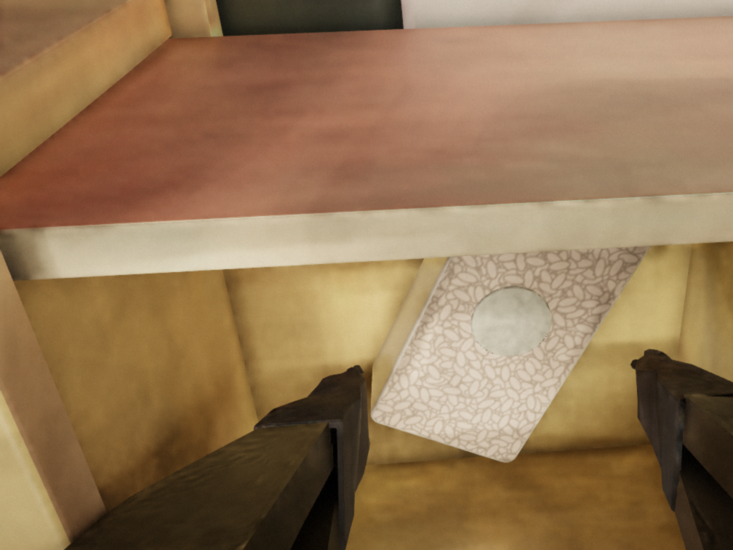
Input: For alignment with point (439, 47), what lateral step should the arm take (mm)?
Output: Something like 10 millimetres to the left.
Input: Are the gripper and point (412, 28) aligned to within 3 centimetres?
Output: no
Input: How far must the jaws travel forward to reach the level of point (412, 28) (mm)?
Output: Roughly 39 millimetres.
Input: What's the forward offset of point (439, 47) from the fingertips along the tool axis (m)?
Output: I'd say 0.019 metres.
